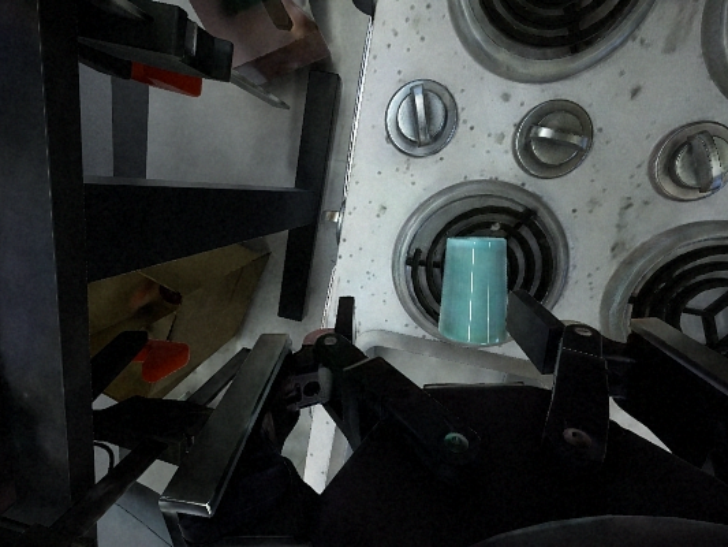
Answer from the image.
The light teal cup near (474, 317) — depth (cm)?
Depth: 20.9 cm.
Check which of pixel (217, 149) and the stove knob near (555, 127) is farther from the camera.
Looks like pixel (217, 149).
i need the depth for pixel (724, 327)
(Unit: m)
I'd estimate 0.243 m.
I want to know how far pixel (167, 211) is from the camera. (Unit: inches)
I'd say 12.8 in.
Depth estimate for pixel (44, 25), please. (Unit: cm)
Depth: 13.2 cm.
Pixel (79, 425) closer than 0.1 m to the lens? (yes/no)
No
